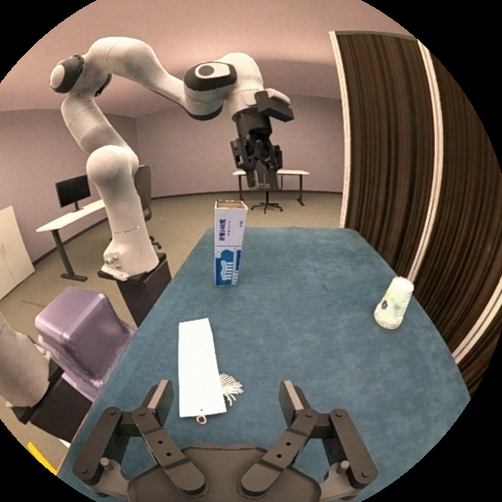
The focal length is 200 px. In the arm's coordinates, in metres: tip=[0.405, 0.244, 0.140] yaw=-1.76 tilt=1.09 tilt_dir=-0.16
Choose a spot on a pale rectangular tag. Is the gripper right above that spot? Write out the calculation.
Pale rectangular tag: at (195, 368)
Spot straight below the gripper: (235, 424)
Offset right in the image ≈ -0.065 m
Offset up in the image ≈ 0.102 m
Image right, in the arm's axes = (cos(yaw), sin(yaw)) = (cos(-1.76), sin(-1.76)) = (-0.188, -0.982)
Image up, in the arm's axes = (-sin(yaw), cos(yaw)) = (0.982, -0.188)
Move = offset right × image right + offset up × image up = -0.065 × (-0.188, -0.982) + 0.102 × (0.982, -0.188) = (0.112, 0.045) m
Target = tip + move = (0.405, 0.244) + (0.112, 0.045) = (0.517, 0.289) m
Distance to move = √(0.112² + 0.045²) = 0.121 m
Lined up (within 0.02 m)? 0.121 ≥ 0.02, so no
